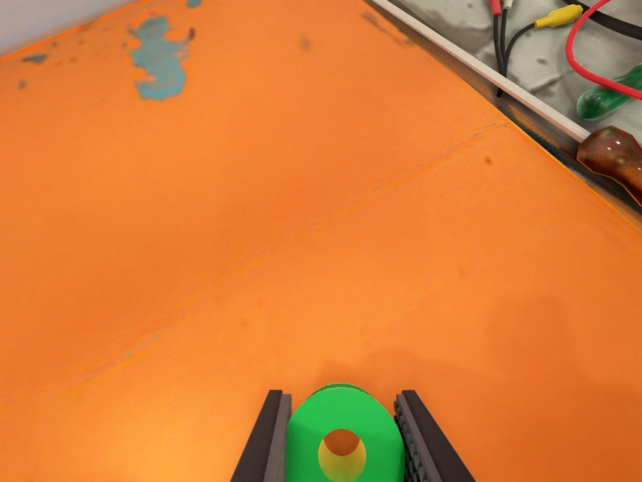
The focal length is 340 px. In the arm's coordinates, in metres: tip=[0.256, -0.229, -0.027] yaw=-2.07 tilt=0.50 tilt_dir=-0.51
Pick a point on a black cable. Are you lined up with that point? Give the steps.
Black cable: pixel (620, 24)
Going straight down, the gripper lands at: (337, 418)
Error right in the picture ≈ 0.185 m
Error up in the picture ≈ 0.223 m
Picture right, in the arm's axes = (cos(yaw), sin(yaw)) = (cos(-2.07), sin(-2.07)) = (-0.479, -0.878)
Picture up, in the arm's axes = (-sin(yaw), cos(yaw)) = (0.878, -0.479)
Move = error right × picture right + error up × picture up = 0.185 × (-0.479, -0.878) + 0.223 × (0.878, -0.479) = (0.107, -0.269) m
New position = tip + move = (0.256, -0.229) + (0.107, -0.269) = (0.363, -0.498) m
Distance to move = √(0.107² + (-0.269)²) = 0.289 m
Lined up (within 0.02 m)? 0.289 ≥ 0.02, so no
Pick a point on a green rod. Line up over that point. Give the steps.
Green rod: pixel (606, 97)
Going straight down, the gripper lands at: (337, 418)
Error right in the picture ≈ 0.150 m
Error up in the picture ≈ 0.156 m
Picture right, in the arm's axes = (cos(yaw), sin(yaw)) = (cos(-2.07), sin(-2.07)) = (-0.479, -0.878)
Picture up, in the arm's axes = (-sin(yaw), cos(yaw)) = (0.878, -0.479)
Move = error right × picture right + error up × picture up = 0.150 × (-0.479, -0.878) + 0.156 × (0.878, -0.479) = (0.065, -0.206) m
New position = tip + move = (0.256, -0.229) + (0.065, -0.206) = (0.321, -0.435) m
Distance to move = √(0.065² + (-0.206)²) = 0.216 m
Lined up already (within 0.02 m)? 0.216 ≥ 0.02, so no
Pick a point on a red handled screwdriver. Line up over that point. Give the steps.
Red handled screwdriver: pixel (599, 154)
Going straight down, the gripper lands at: (337, 418)
Error right in the picture ≈ 0.137 m
Error up in the picture ≈ 0.121 m
Picture right, in the arm's axes = (cos(yaw), sin(yaw)) = (cos(-2.07), sin(-2.07)) = (-0.479, -0.878)
Picture up, in the arm's axes = (-sin(yaw), cos(yaw)) = (0.878, -0.479)
Move = error right × picture right + error up × picture up = 0.137 × (-0.479, -0.878) + 0.121 × (0.878, -0.479) = (0.041, -0.178) m
New position = tip + move = (0.256, -0.229) + (0.041, -0.178) = (0.297, -0.407) m
Distance to move = √(0.041² + (-0.178)²) = 0.183 m
Lined up already (within 0.02 m)? 0.183 ≥ 0.02, so no
